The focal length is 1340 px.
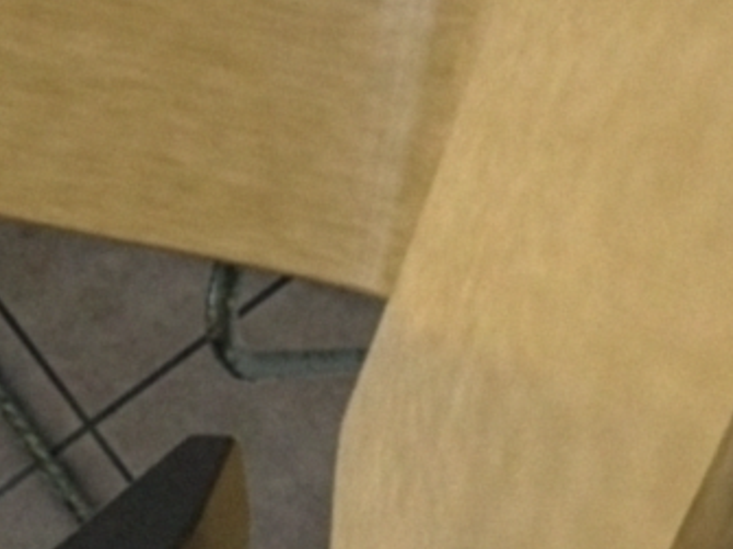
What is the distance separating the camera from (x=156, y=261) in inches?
36.77

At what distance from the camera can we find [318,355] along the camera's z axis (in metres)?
0.556

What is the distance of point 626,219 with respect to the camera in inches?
3.80

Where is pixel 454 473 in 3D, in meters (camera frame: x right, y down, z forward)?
(0.009, 0.021, 0.137)

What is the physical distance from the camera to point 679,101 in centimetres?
9.2

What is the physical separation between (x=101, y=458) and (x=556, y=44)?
82.5cm

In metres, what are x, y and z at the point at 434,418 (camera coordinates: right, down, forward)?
(0.008, 0.018, 0.164)

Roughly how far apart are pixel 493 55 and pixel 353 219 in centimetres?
21.6

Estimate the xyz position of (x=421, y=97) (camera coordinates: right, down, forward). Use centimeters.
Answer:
(1.8, -5.8, 44.8)

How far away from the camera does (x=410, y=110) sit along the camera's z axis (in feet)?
1.480

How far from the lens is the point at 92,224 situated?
1.571 ft

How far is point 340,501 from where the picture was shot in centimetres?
23.4

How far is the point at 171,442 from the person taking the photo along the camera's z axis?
0.942 meters

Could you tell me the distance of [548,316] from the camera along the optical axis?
11.5 cm
